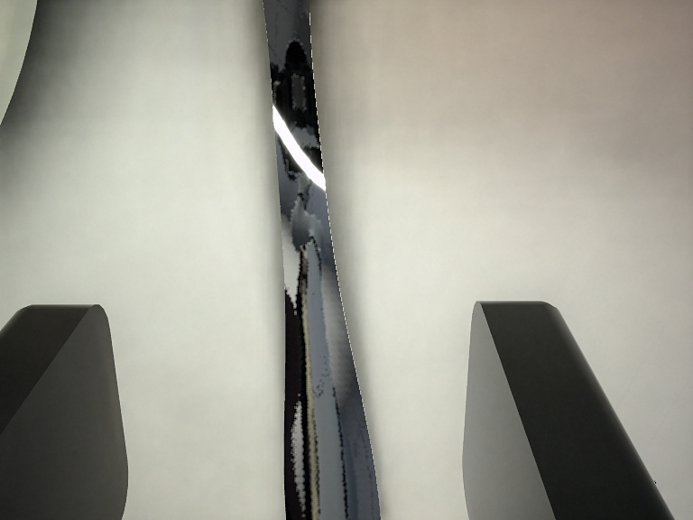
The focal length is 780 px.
(1) Tell me the along-axis distance from the gripper's tips to the spot at (x=356, y=80).
Solution: 6.1cm
(2) Is the gripper's aim off the spot at (x=356, y=80) by no more than 0.8cm?
Solution: nope
(3) I'm the arm. In my wrist camera, how far is the spot at (x=642, y=128) above or below where I'm pointing?
Solution: 1.1cm up
(4) Depth reading at the silver spoon at pixel (x=326, y=382)?
Solution: 13.8cm
(5) How far is the spot at (x=346, y=26) from me, looking through this camera?
Solution: 11.7cm
(6) Quick one: depth of the spot at (x=642, y=128)?
Solution: 12.3cm
(7) left/right + up/down from the tool axis to the spot at (x=346, y=26)
Solution: 0.5cm right / 2.6cm up
(8) How far is the silver spoon at pixel (x=326, y=382) laterally from where the fingertips are?
Solution: 0.1cm right
